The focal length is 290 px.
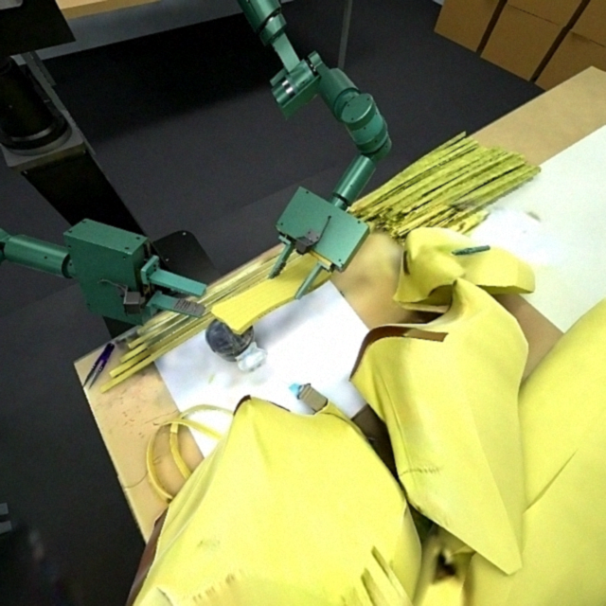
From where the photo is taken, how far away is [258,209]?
1.901 metres

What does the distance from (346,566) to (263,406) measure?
231 millimetres

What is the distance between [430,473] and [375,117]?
56.0 centimetres

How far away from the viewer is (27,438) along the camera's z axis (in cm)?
125.0

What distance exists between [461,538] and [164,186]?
2259 mm

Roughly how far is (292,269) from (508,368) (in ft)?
1.481

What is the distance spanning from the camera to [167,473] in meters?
0.574

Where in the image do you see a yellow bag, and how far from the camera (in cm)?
(268, 486), 38.8 cm

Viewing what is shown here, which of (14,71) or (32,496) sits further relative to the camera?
(32,496)

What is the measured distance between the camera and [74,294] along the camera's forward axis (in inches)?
61.91

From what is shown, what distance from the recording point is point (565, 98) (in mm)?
1257

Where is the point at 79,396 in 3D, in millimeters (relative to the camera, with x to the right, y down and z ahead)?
(-1038, 433, 1336)

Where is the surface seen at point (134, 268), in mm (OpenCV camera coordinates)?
(-231, -47, 396)

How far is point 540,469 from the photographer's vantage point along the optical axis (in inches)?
17.52

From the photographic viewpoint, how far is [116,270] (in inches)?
15.66

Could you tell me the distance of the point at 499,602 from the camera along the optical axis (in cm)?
37.2

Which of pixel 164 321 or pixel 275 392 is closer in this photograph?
pixel 275 392

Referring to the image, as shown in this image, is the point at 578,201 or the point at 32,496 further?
the point at 32,496
